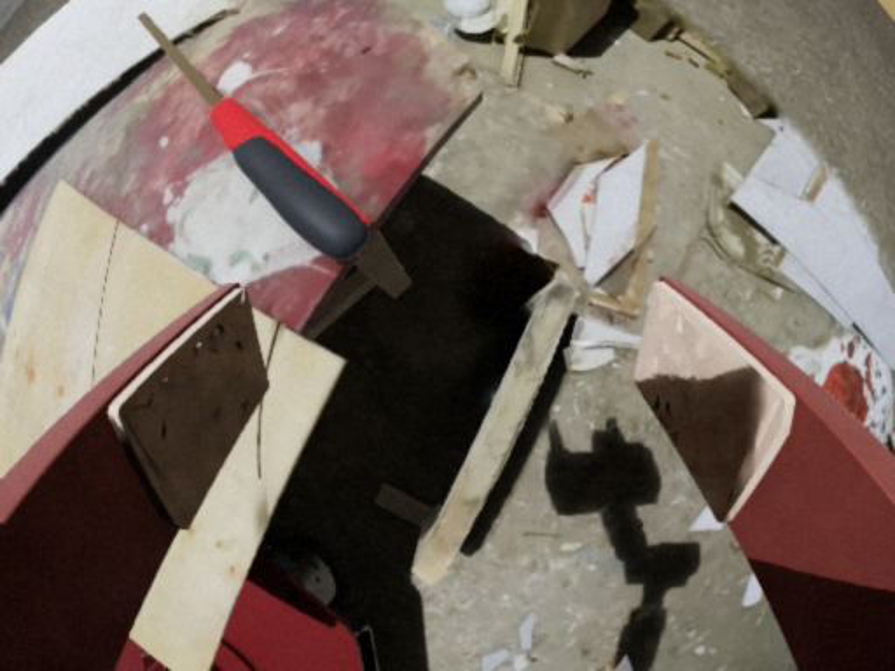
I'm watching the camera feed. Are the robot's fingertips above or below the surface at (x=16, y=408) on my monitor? above
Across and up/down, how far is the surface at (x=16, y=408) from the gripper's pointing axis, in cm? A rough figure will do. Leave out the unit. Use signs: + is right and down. -38, 12
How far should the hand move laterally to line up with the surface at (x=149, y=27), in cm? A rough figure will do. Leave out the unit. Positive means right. -26
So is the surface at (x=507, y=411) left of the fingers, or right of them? right
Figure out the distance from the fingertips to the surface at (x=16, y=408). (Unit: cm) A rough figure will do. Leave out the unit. 41
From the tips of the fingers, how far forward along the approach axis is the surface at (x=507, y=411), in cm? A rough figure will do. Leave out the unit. 30
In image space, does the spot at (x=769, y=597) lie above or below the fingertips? below
